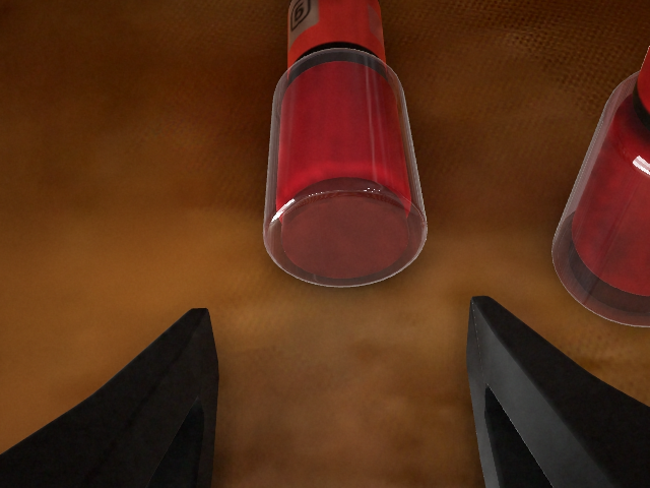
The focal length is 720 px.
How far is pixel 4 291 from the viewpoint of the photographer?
0.146 m

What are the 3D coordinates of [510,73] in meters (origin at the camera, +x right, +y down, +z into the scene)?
(0.045, -0.042, 0.176)

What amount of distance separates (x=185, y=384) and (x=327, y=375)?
3.9 centimetres

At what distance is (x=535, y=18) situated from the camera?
18.7cm

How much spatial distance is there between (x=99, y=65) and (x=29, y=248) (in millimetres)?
58

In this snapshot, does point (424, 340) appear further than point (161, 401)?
Yes

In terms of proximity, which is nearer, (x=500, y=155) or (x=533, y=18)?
(x=500, y=155)

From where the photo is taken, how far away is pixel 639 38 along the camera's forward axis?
0.593 feet

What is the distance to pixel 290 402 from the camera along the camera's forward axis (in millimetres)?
129

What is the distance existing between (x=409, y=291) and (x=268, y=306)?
2.8 cm

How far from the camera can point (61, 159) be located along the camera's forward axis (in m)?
0.167

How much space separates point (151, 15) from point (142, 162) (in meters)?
0.054

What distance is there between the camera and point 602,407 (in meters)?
0.074

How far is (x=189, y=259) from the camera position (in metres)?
0.148

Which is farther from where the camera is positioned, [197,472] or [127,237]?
[127,237]

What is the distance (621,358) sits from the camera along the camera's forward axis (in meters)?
0.130

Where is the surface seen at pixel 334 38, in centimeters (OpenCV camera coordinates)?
(0.2, -4.2, 14.8)
